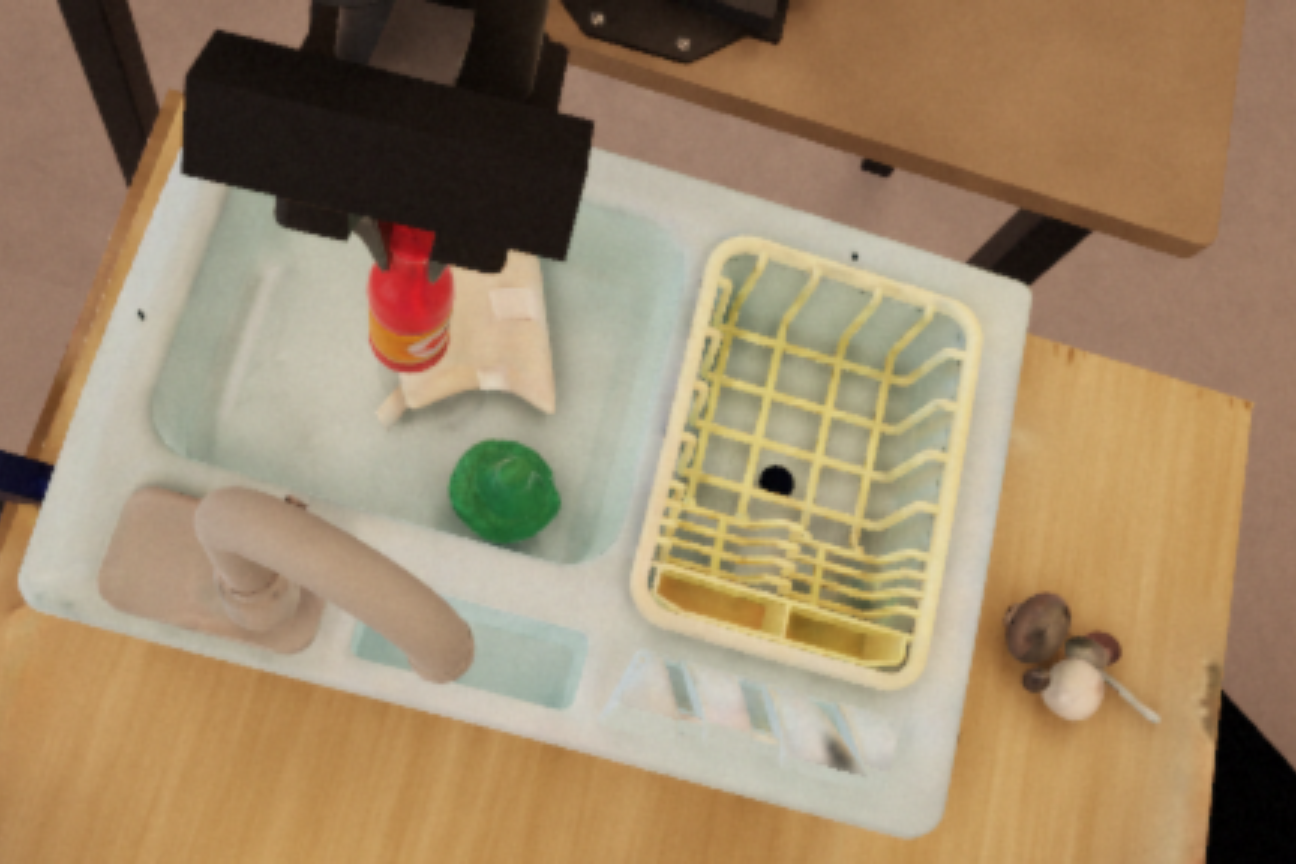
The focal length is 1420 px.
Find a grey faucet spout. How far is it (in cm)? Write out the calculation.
Location: (250, 538)
Edges: (201, 542), (464, 618)
Size in the image = √((464 - 201)² + (618 - 542)²) = 274 px
Real size ≈ 8.2 cm
Distance = focal length × real size / size in the image = 1420 × 8.2 / 274 = 42.5 cm
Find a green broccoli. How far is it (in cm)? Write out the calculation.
Location: (502, 472)
Edges: (465, 451), (542, 529)
Size in the image = √((542 - 465)² + (529 - 451)²) = 110 px
Real size ≈ 4.9 cm
Distance = focal length × real size / size in the image = 1420 × 4.9 / 110 = 63.3 cm
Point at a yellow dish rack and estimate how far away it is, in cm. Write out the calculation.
Location: (802, 637)
Edges: (768, 659), (863, 270)
Size in the image = √((863 - 768)² + (659 - 270)²) = 400 px
Real size ≈ 18.5 cm
Distance = focal length × real size / size in the image = 1420 × 18.5 / 400 = 65.7 cm
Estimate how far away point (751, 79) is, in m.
0.806
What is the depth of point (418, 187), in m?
0.325
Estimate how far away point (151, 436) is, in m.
0.579
